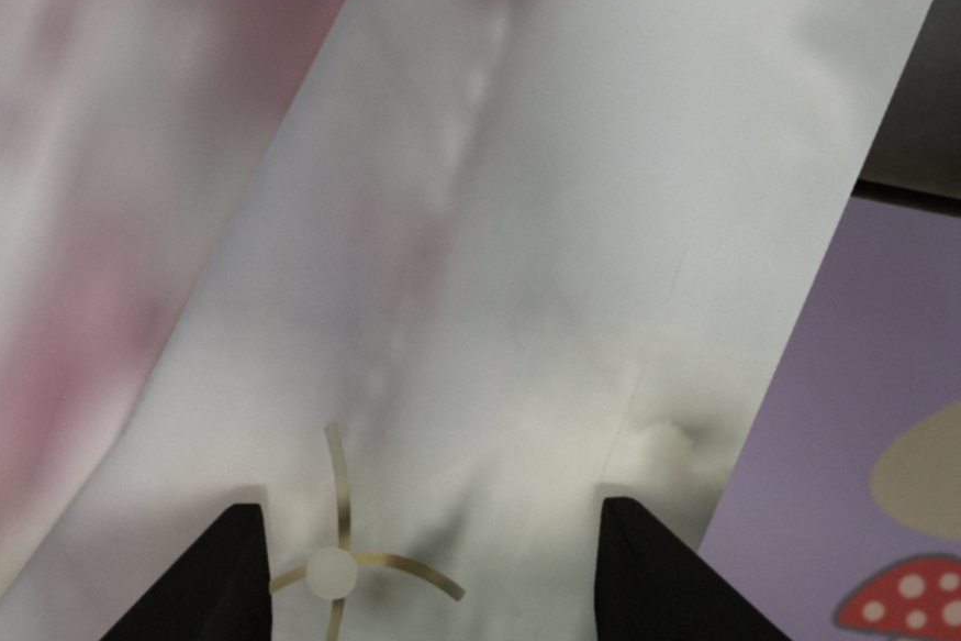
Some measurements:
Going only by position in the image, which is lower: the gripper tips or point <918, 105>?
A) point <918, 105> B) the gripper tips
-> B
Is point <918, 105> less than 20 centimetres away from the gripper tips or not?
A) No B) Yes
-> A
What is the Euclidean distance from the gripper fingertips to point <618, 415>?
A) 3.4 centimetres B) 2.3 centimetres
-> B
